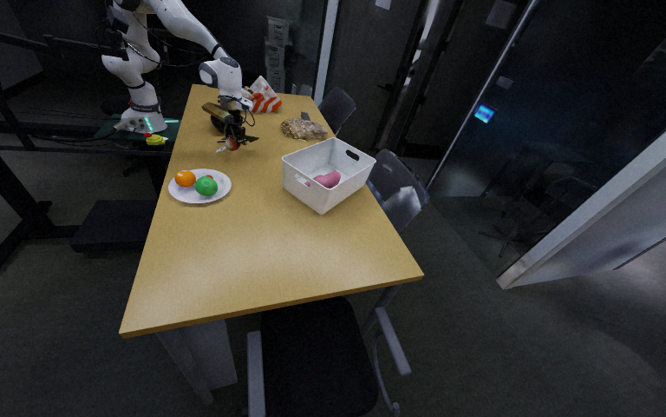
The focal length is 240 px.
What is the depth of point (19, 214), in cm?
153.8
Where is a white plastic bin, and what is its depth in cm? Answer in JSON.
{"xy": [321, 195], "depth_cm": 95.0}
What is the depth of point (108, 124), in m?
1.345
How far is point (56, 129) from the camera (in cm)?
129.3
